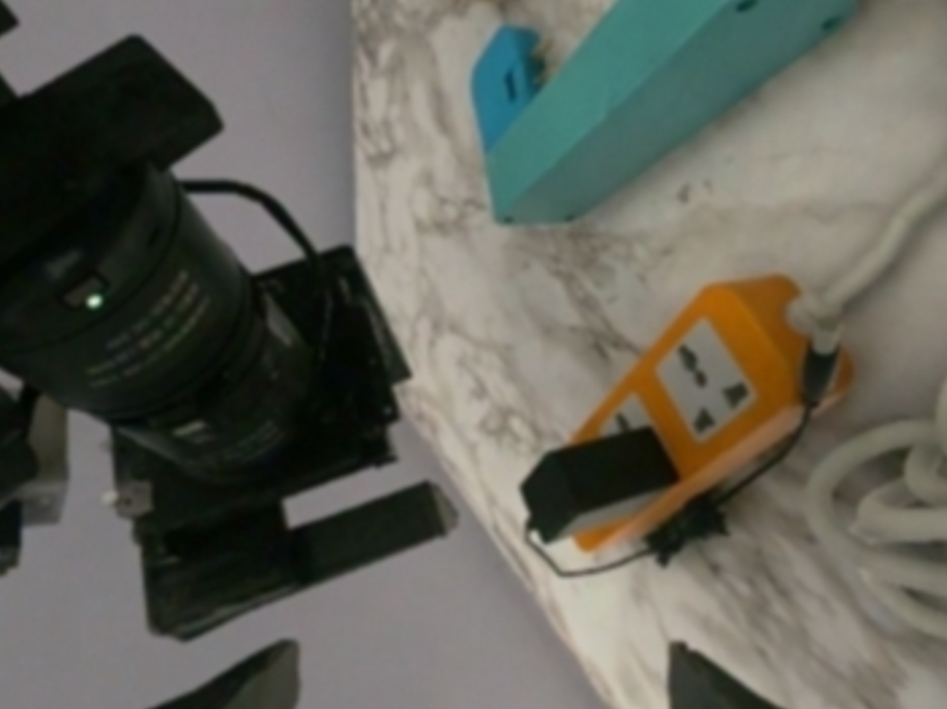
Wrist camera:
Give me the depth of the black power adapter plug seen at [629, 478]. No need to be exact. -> ~22 centimetres
